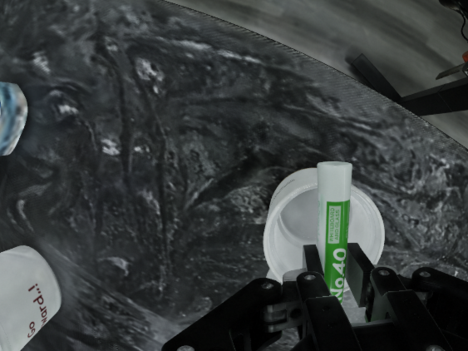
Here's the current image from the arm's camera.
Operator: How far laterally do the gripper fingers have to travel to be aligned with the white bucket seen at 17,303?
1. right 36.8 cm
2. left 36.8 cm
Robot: 2. left 36.8 cm
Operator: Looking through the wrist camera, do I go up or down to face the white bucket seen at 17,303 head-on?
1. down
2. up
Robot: 1. down
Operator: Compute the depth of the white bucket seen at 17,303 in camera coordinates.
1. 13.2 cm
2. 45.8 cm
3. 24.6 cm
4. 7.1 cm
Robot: 3. 24.6 cm
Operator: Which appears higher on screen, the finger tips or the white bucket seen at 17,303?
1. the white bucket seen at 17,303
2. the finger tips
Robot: 2. the finger tips
